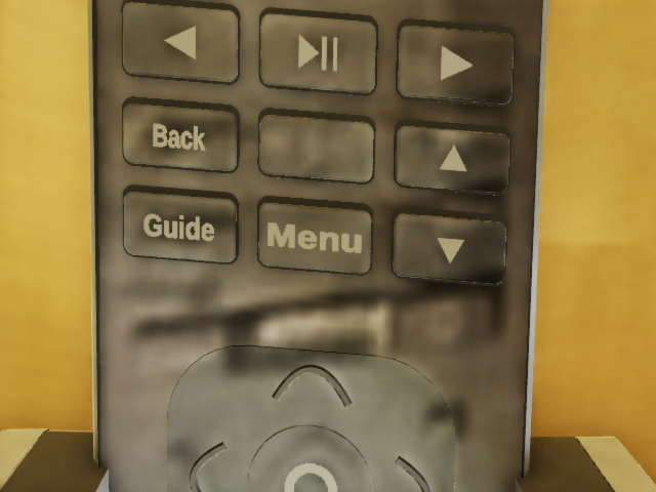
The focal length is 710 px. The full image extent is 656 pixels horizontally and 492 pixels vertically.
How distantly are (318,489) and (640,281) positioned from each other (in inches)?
3.07

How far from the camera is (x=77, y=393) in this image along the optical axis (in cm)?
12.2

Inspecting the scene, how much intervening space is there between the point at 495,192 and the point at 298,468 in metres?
0.035

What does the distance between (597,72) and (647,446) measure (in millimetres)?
68

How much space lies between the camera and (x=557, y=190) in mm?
135

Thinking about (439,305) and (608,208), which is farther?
(608,208)

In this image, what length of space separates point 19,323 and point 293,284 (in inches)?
2.80

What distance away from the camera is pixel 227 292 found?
7.3 centimetres

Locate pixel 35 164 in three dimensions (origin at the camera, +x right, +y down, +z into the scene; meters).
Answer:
(-0.054, -0.015, 0.131)

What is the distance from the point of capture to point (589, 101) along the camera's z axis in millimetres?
135

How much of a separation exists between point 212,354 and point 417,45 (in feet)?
0.123

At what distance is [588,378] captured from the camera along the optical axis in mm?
123

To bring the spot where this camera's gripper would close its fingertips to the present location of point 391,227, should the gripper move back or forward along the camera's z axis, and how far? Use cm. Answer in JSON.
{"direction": "back", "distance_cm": 1.7}

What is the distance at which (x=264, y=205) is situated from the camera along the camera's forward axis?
2.81 inches

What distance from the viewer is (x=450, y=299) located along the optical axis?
0.073 meters

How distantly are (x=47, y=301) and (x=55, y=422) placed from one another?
21 mm

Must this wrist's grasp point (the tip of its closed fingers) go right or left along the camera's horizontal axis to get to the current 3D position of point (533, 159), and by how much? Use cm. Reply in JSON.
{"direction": "right", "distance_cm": 2.3}

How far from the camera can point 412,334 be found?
7.3 cm

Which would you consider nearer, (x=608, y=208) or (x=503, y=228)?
(x=503, y=228)

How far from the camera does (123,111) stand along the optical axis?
0.071 m

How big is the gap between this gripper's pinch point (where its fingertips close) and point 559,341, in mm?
59

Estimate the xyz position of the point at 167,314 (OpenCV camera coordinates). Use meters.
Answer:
(-0.017, 0.007, 0.073)

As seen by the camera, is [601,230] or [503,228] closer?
[503,228]

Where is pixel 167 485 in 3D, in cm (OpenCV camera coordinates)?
(-1.7, 2.5, 7.5)

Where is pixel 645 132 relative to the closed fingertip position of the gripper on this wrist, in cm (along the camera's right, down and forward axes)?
(6.0, -5.0, 4.1)
